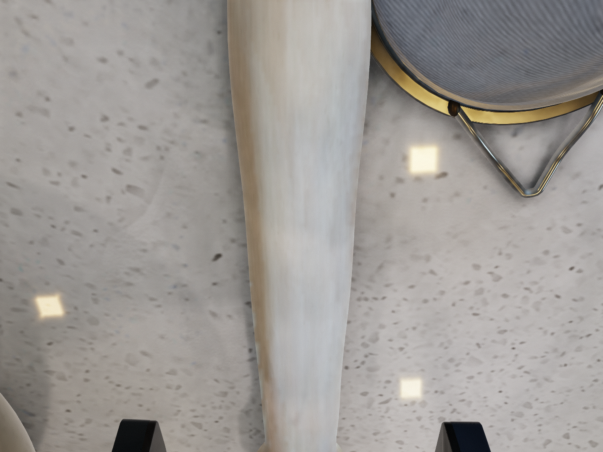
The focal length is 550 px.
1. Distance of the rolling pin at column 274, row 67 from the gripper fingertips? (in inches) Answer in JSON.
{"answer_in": 3.1}
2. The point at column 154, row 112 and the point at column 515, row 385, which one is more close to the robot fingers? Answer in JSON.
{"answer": "point at column 154, row 112"}
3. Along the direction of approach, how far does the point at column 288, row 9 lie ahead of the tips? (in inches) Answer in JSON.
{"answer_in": 2.2}
